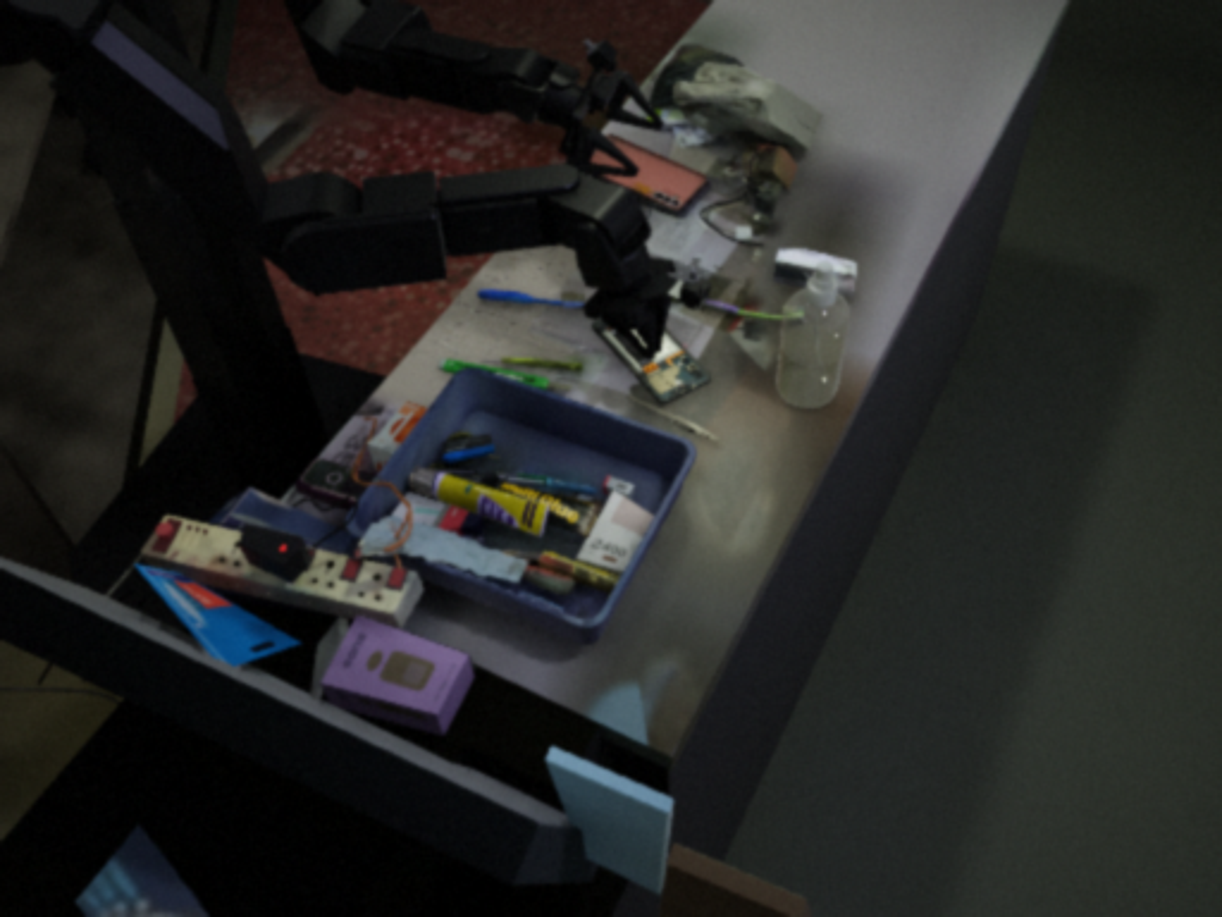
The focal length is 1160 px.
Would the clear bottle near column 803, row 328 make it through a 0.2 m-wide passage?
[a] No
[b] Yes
[b] Yes

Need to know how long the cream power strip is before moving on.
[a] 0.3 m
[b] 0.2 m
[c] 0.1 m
[a] 0.3 m

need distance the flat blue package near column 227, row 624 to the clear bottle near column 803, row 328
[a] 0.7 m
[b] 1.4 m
[a] 0.7 m

